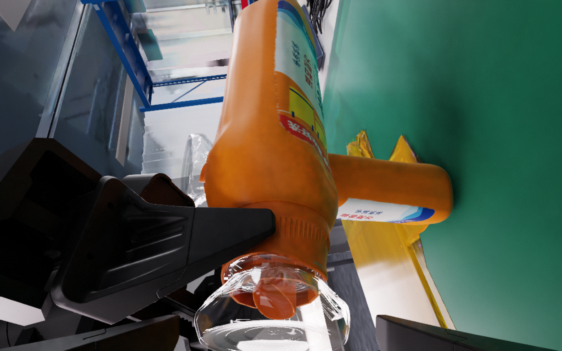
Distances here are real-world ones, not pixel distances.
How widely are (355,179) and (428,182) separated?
9.5cm

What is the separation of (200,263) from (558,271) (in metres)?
0.278

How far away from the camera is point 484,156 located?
0.289m

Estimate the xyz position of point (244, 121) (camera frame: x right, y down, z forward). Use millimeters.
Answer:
(-19, -28, 157)

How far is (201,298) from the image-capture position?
19.2cm

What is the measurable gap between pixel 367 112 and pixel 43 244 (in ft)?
1.673

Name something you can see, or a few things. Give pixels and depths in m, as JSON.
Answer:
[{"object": "orange bottle", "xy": [394, 188], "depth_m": 0.296}]

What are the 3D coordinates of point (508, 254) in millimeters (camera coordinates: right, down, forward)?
(212, 74, 280)

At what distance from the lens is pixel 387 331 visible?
0.380 ft

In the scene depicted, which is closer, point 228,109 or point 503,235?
point 228,109

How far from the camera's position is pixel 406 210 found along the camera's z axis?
0.308m

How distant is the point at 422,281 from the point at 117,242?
430 millimetres

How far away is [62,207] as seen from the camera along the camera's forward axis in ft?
0.438

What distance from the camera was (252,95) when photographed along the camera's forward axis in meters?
0.173

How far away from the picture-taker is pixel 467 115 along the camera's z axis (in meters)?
0.303

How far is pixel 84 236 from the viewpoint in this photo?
0.114 m
